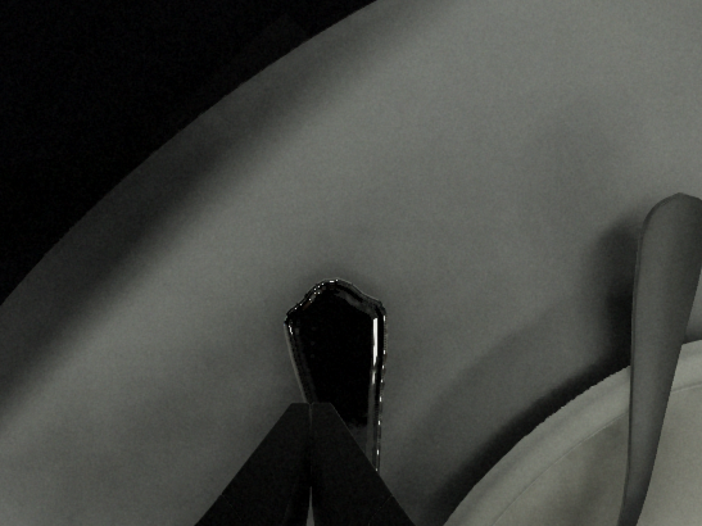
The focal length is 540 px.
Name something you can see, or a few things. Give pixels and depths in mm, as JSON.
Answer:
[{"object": "silver spoon", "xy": [671, 241], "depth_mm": 94}]

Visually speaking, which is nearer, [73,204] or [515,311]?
[515,311]

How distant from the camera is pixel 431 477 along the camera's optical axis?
0.422 ft

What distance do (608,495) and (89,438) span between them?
145 mm

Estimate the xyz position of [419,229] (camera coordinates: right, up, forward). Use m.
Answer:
(0.015, 0.007, 0.114)

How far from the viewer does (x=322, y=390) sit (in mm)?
119

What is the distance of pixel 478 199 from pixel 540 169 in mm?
16

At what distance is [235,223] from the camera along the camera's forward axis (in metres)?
0.112

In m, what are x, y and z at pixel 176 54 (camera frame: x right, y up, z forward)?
(-0.275, 0.342, 0.793)

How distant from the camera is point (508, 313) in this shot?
119 millimetres

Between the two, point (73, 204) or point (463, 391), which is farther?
point (73, 204)

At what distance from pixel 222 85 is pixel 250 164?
26.94 inches

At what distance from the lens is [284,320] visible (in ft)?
0.385

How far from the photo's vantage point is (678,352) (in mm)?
104

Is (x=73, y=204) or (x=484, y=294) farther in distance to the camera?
(x=73, y=204)

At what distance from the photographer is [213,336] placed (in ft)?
0.385

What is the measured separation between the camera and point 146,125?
2.677ft

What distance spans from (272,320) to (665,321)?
86 mm
